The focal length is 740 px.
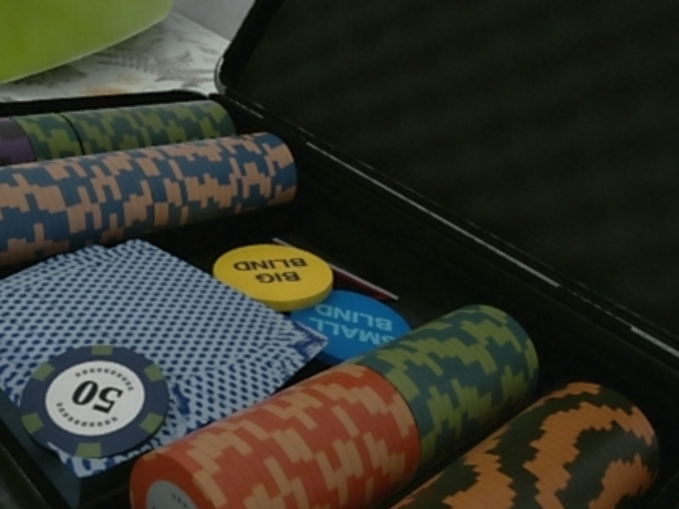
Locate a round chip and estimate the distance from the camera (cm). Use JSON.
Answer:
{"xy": [87, 390], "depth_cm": 19.5}

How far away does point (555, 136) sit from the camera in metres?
0.324

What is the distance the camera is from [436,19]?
1.190 feet

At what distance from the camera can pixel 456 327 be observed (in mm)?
237

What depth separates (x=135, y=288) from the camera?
24.8cm

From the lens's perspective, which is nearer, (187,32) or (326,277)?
(326,277)

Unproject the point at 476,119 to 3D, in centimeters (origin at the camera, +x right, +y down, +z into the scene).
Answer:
(6.1, -6.0, 34.0)

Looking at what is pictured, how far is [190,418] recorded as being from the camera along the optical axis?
201mm

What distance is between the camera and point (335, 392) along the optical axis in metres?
0.193

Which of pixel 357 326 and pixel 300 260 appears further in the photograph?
pixel 300 260

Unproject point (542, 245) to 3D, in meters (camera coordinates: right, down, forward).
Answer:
(0.083, -0.003, 0.313)

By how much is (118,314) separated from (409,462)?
4.07 inches

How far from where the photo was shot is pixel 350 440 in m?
0.182

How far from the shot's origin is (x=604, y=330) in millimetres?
271

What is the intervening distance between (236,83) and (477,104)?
14.1 centimetres

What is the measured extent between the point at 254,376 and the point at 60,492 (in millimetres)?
66

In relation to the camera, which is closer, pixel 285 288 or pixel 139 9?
pixel 285 288

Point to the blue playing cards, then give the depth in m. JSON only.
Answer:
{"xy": [149, 301], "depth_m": 0.243}

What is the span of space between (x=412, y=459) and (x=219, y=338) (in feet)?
0.247
